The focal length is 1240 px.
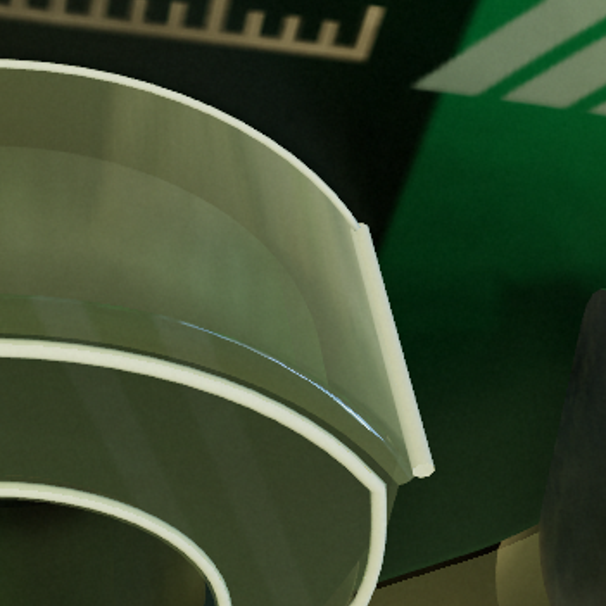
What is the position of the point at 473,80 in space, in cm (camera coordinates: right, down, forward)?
(1.1, -1.5, 8.5)

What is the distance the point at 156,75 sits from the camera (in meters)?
0.08

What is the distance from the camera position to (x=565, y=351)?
4.15 inches

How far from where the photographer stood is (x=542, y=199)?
0.306 feet

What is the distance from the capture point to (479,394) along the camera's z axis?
0.11m

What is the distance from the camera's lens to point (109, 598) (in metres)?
0.10

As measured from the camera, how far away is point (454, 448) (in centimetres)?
11.2

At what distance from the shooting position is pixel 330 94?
8.4cm

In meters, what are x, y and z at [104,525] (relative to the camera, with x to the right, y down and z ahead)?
(-0.017, 0.019, 0.105)

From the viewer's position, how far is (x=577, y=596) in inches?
2.90

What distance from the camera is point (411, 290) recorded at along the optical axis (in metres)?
0.10
